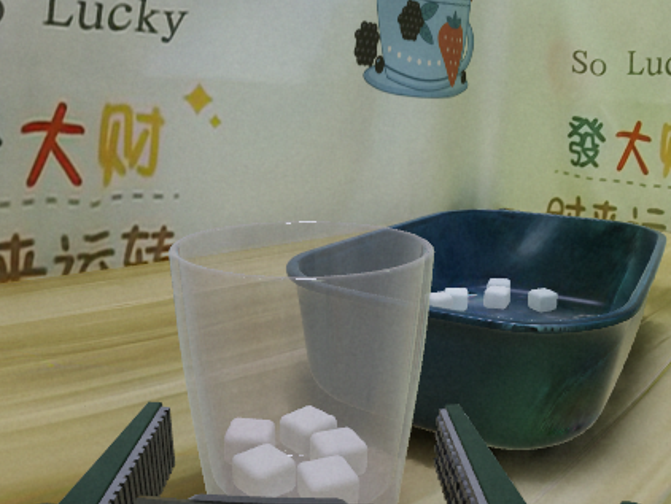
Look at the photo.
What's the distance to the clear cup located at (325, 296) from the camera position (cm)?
15cm
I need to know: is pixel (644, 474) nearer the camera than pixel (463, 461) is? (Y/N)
N
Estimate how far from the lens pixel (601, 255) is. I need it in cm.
40cm
